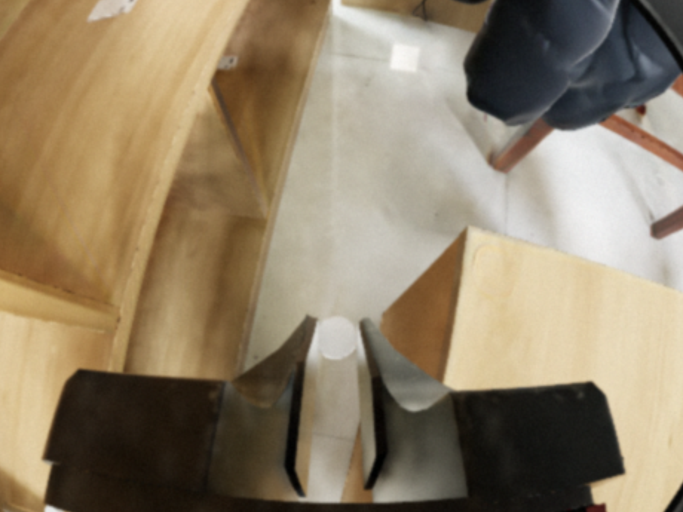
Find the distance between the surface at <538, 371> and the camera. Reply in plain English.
The estimated depth of the surface at <538, 371> from the camera is 20 centimeters.
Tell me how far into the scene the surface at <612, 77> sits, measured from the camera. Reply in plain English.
Along the camera's viewing axis, the surface at <612, 77> is 34 centimeters out.
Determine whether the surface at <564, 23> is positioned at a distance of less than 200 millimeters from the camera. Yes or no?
No.
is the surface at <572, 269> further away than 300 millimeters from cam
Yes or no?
No.
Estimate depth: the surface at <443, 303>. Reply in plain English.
The surface at <443, 303> sits 24 centimeters from the camera.
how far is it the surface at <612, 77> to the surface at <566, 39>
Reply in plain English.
The surface at <612, 77> and the surface at <566, 39> sit about 13 centimeters from each other.
